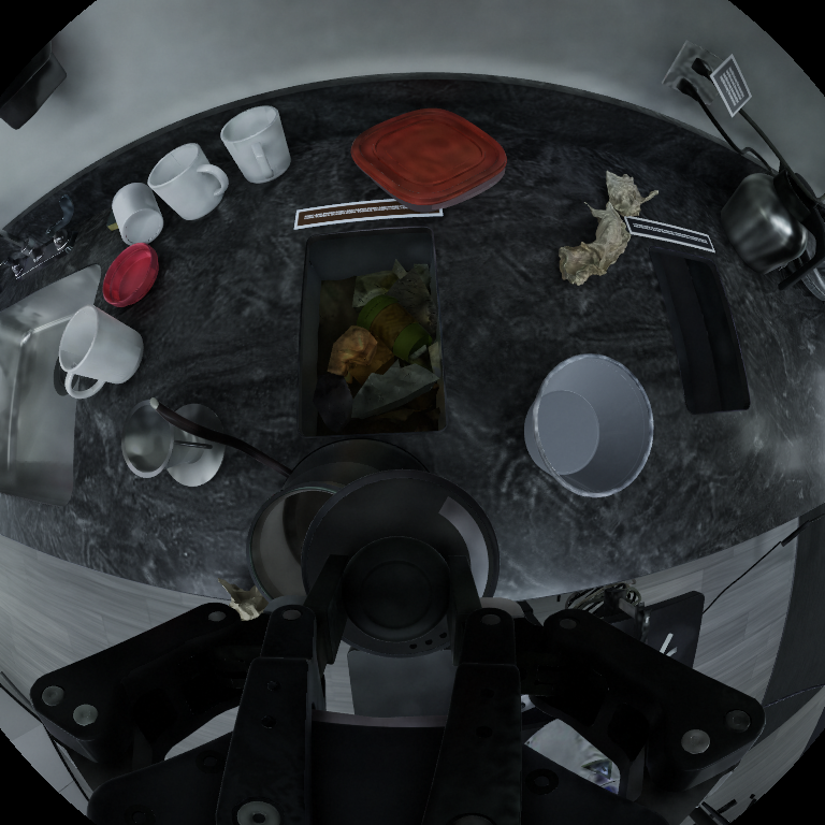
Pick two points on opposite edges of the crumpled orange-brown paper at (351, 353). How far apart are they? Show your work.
Actual span ≈ 8.7 cm
Edge pixels: (333, 373), (370, 334)
Apparent span = √((370 − 333)² + (373 − 334)²) = 54 px
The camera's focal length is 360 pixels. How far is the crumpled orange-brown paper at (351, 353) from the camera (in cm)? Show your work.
Depth = focal length × actual span / apparent span = 360 × 8.7 / 54 = 58.0 cm
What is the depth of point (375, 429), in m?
0.57
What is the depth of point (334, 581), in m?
0.10
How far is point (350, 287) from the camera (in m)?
0.68
